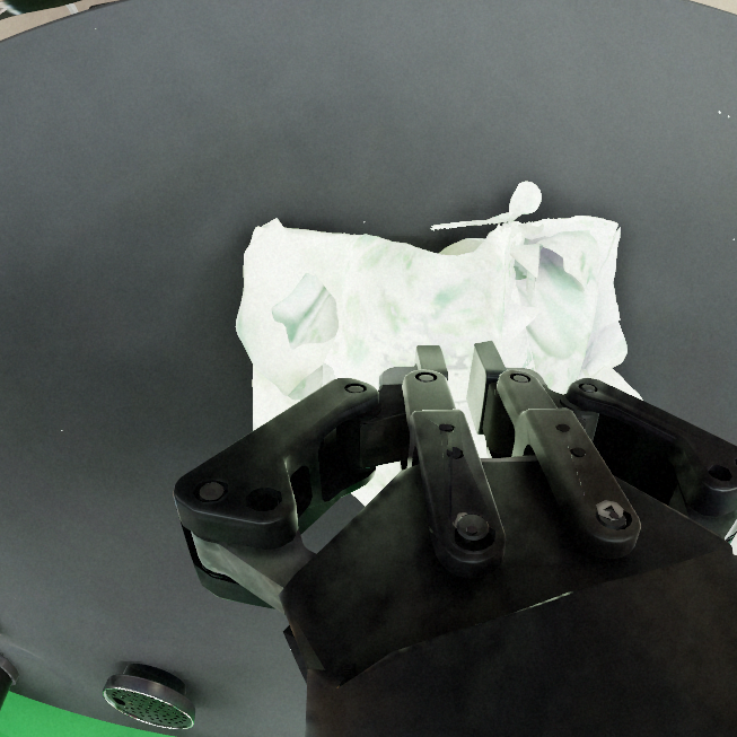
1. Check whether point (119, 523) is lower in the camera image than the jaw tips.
yes
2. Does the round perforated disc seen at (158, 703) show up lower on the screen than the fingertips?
yes
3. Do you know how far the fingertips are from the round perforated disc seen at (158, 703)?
41.5 centimetres
